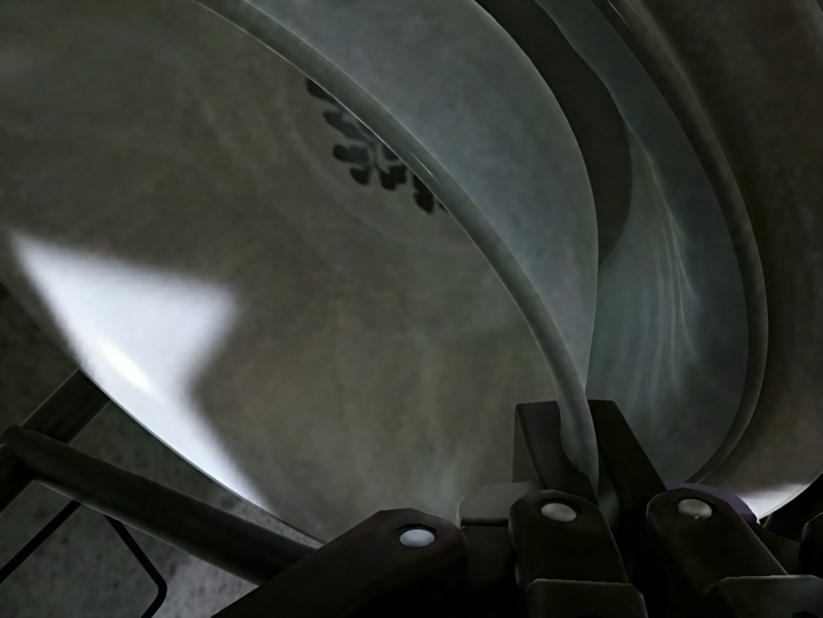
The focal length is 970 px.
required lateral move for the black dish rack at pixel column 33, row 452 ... Left
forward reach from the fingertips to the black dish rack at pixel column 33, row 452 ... 0.13 meters
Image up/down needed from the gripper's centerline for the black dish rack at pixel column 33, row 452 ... Down
